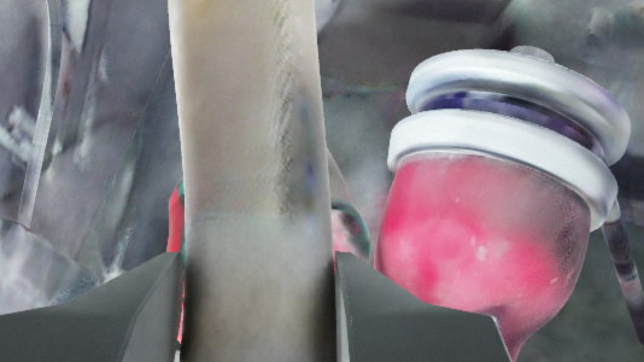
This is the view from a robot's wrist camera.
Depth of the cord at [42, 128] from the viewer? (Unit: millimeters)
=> The depth is 301 mm.
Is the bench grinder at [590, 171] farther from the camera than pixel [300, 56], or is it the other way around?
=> The bench grinder at [590, 171], it's more distant.
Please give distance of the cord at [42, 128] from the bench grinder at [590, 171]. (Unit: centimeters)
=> Straight line: 16.0 cm.
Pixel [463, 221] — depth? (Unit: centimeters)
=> Close to 22.3 cm.
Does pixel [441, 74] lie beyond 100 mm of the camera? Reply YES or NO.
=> YES
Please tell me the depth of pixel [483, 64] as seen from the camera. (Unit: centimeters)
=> I'd say 23.3 cm.
